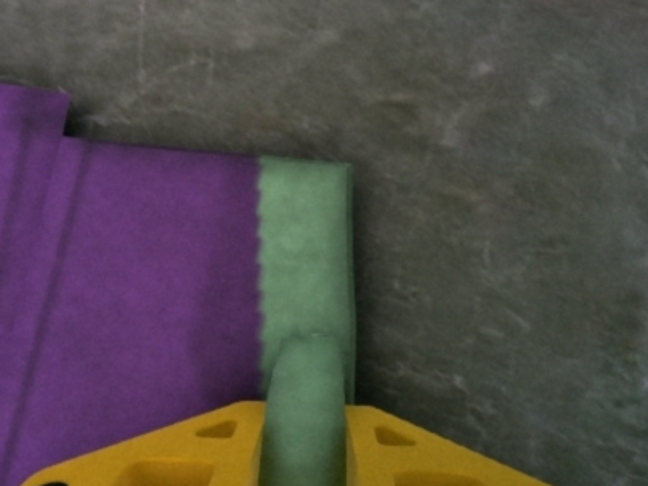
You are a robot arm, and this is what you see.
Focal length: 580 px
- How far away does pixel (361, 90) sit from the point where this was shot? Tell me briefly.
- The z-distance from the camera to pixel (361, 90) is 0.12m.
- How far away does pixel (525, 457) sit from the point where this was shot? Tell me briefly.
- The z-distance from the camera to pixel (525, 457) is 0.11m.
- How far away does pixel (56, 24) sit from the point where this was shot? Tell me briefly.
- The z-distance from the camera to pixel (56, 24) is 0.12m.
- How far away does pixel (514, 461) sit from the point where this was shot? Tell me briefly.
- The z-distance from the camera to pixel (514, 461) is 0.11m.
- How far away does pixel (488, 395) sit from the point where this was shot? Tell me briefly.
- The z-distance from the camera to pixel (488, 395) is 0.11m.
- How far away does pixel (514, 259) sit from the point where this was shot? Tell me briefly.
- The z-distance from the camera to pixel (514, 259) is 0.11m.
